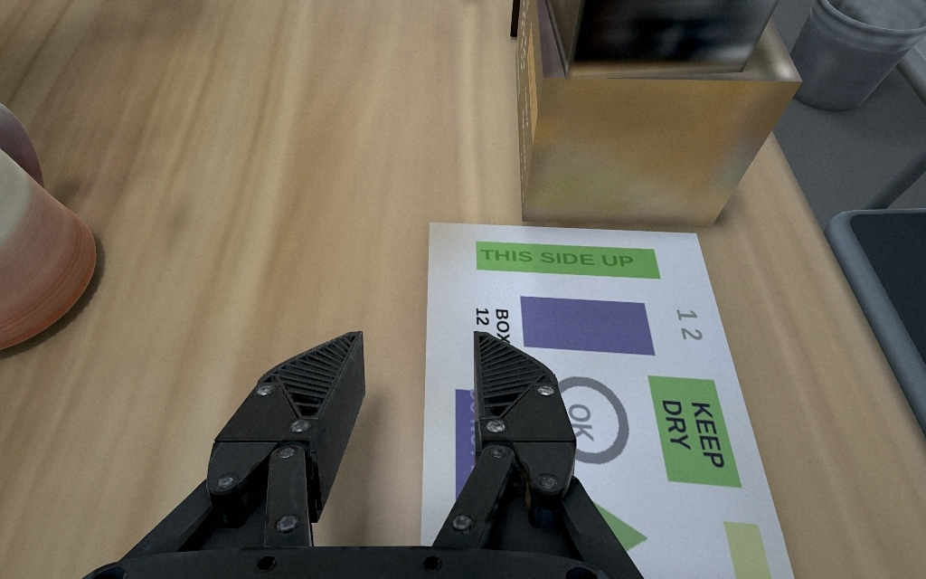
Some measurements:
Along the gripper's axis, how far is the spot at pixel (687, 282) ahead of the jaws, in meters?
0.070
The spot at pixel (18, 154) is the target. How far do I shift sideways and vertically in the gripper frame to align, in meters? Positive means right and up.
(-0.216, +0.071)
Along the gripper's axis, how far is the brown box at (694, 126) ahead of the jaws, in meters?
0.058
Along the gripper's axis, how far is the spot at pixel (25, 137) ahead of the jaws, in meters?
0.094
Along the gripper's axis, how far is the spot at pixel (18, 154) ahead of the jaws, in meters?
0.092
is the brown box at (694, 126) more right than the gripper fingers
Yes
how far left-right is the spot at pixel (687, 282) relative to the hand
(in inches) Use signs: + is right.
+4.9
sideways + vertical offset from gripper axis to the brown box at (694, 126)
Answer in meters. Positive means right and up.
(+0.113, +0.085)
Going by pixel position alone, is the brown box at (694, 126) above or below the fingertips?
Above
